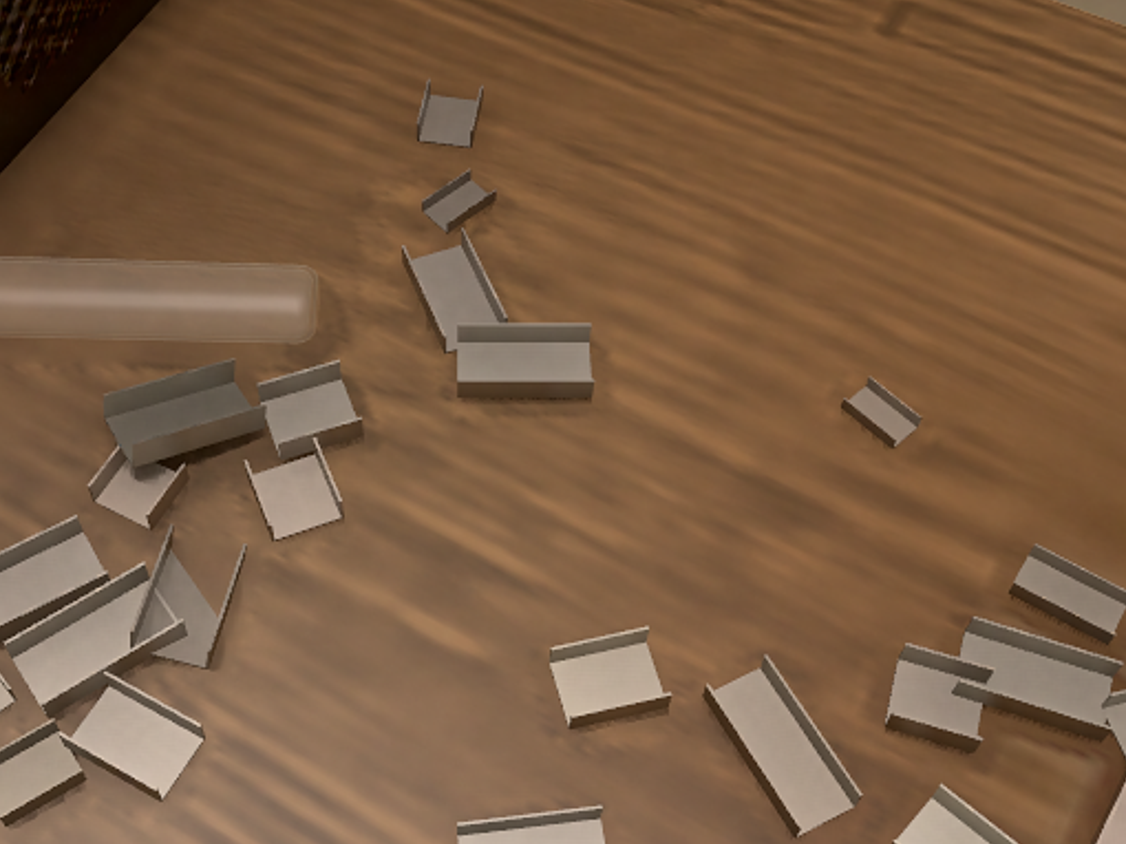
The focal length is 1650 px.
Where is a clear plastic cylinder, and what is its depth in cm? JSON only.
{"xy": [274, 308], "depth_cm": 26.7}
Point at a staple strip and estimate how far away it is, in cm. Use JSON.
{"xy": [813, 787], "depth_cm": 23.1}
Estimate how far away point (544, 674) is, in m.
0.24
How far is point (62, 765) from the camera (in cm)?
23.4
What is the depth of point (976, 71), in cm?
30.6
